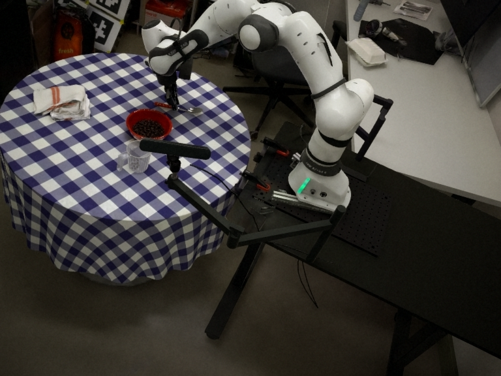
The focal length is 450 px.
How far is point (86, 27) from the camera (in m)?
2.775
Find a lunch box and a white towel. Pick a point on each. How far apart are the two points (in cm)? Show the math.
Lunch box: at (366, 53), depth ≈ 235.5 cm
White towel: at (68, 109), depth ≈ 162.0 cm
Gap across the image ≈ 132.7 cm
Depth gap = 235.5 - 162.0 = 73.5 cm
Straight-line distance = √(gap across the image² + depth gap²) = √(132.7² + 73.5²) = 151.7 cm
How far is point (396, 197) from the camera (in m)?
1.684
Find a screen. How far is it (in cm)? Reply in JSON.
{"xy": [469, 21], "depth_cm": 249.0}
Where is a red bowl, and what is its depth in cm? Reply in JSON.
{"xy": [139, 113], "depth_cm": 167.9}
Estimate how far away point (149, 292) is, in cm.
207.1
